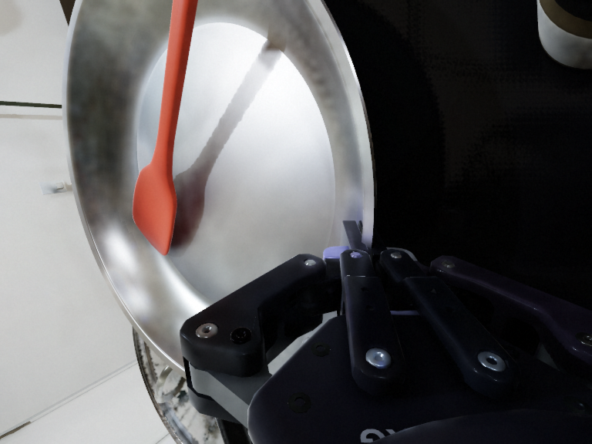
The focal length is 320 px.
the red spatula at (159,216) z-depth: 28.8 cm
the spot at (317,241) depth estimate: 21.2 cm
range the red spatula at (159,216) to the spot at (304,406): 25.4 cm
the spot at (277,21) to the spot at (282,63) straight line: 2.2 cm
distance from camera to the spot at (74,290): 172.1 cm
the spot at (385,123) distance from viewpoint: 18.5 cm
